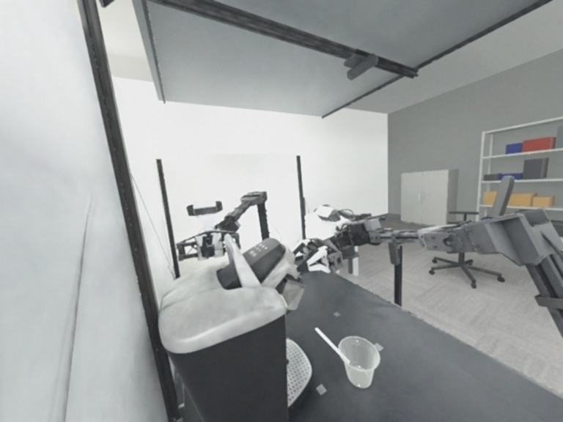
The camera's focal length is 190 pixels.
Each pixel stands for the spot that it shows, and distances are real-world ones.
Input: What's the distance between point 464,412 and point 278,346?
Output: 0.431 m
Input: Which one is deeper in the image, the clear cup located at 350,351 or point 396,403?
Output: The clear cup located at 350,351
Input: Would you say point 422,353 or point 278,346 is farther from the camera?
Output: Point 422,353
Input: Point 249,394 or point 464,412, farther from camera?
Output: Point 464,412
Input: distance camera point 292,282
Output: 0.430 m
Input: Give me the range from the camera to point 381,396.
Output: 0.434 m
